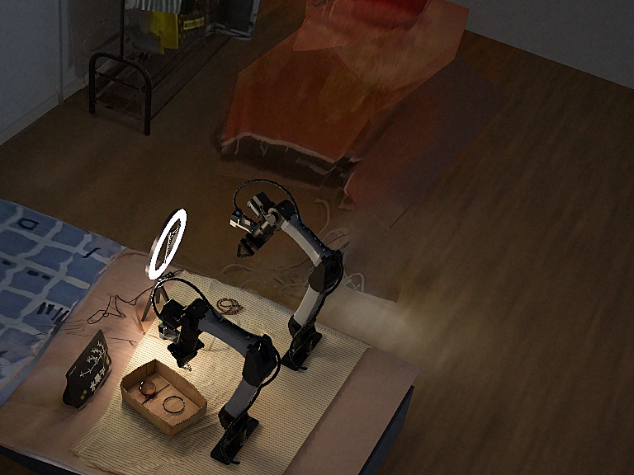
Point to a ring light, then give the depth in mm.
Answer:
(168, 256), 3517 mm

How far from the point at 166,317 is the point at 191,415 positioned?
1.325 ft

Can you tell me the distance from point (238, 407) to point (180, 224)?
66.4cm

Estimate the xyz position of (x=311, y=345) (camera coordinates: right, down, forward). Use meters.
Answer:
(-0.019, 0.376, 3.596)

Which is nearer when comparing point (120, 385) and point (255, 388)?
point (255, 388)

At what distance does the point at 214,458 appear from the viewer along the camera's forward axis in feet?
10.494

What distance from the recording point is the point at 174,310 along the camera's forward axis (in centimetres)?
307.4

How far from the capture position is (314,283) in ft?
10.897

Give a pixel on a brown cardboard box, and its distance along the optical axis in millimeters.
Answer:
(182, 388), 3372 millimeters

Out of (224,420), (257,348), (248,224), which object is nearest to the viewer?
(257,348)

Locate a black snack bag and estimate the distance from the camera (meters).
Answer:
[97,355], 3.344 meters

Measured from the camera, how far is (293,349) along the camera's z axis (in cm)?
357.2

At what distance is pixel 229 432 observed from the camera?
3.213 meters

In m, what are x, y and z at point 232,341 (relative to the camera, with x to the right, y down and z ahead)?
(-0.243, 0.300, 2.987)

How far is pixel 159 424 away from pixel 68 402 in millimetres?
300

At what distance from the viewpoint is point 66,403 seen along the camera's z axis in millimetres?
3280

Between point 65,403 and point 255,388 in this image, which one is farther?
point 65,403

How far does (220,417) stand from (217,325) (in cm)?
36.2

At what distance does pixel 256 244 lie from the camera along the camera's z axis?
3427 mm

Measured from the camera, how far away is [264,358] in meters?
3.007
